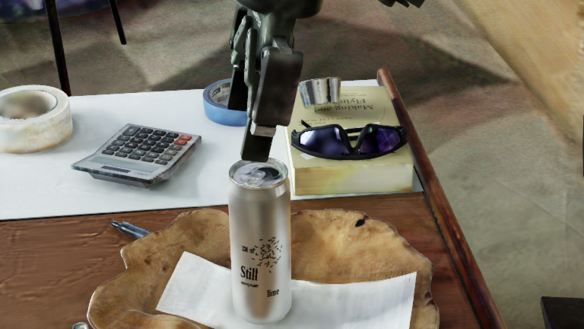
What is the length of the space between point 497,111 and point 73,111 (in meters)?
1.110

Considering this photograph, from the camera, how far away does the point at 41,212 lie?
1131 mm

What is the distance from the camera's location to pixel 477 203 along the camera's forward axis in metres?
1.866

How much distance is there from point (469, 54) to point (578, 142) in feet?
1.393

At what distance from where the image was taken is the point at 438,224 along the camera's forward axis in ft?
3.660

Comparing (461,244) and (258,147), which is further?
(461,244)

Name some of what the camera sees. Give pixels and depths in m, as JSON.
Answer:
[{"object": "black glasses", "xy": [372, 135], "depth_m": 1.156}, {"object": "silver can", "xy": [266, 225], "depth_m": 0.880}, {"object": "silver calculator", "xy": [121, 162], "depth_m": 1.187}, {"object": "dark pen", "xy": [122, 228], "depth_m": 1.094}, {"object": "cream tape roll", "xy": [24, 132], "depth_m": 1.228}, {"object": "metal measuring cup", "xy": [309, 91], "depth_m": 1.229}]

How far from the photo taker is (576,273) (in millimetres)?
1684

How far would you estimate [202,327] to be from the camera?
3.078 feet

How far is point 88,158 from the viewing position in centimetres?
119.2

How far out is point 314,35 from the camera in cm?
252.5

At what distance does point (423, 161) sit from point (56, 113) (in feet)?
1.487

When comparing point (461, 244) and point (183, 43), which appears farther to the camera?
point (183, 43)

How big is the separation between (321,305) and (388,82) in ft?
1.604

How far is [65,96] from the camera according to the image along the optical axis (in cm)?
128.7

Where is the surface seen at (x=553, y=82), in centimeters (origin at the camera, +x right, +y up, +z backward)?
(60.4, 18.9, -233.5)

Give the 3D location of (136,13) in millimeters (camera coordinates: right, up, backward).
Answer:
(-410, 398, -2659)

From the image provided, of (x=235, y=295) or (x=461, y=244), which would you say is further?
(x=461, y=244)
